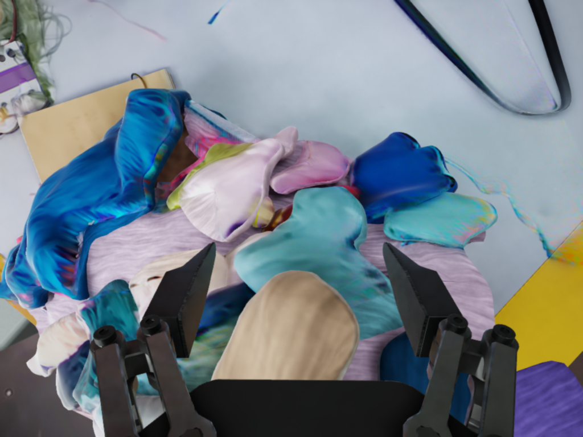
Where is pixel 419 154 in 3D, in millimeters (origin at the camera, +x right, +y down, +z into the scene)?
(142, -71, 397)

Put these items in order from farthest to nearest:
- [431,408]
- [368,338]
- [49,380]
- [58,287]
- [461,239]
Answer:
[49,380]
[58,287]
[461,239]
[368,338]
[431,408]

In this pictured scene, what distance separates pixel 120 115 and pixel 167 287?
0.416m

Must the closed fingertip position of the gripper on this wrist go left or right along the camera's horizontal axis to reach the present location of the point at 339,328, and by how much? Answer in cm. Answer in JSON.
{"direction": "right", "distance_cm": 2.4}

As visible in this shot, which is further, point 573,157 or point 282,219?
point 573,157

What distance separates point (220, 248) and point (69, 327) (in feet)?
0.592

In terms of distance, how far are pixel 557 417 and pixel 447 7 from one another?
50.1 centimetres

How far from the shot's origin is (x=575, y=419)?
1.065 ft

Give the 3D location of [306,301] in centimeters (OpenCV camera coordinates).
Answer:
(0.9, 4.9, 21.4)

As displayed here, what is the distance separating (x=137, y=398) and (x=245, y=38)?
0.442 meters

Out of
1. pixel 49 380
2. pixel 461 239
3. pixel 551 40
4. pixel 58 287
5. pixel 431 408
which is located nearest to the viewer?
pixel 431 408

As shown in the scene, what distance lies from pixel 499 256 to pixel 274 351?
1.378ft

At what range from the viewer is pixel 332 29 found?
492 millimetres

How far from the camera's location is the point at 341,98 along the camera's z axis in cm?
49.4

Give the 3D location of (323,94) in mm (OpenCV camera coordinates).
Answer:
(43, -170, 494)

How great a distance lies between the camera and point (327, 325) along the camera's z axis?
0.212m

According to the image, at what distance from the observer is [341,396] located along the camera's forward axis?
9.4 cm

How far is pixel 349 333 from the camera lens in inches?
8.37

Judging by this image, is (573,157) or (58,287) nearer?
(58,287)

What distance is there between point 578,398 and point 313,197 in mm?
304

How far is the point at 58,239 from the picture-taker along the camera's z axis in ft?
1.218

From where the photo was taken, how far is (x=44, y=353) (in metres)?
0.376

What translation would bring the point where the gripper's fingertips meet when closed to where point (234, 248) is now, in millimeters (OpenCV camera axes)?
(-56, 16, 148)

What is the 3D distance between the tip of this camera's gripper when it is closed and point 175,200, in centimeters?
23.0

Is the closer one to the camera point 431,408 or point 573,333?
point 431,408

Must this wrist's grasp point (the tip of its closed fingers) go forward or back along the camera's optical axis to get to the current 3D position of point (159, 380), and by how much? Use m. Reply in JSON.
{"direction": "back", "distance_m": 0.093}

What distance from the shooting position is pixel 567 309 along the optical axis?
0.505 metres
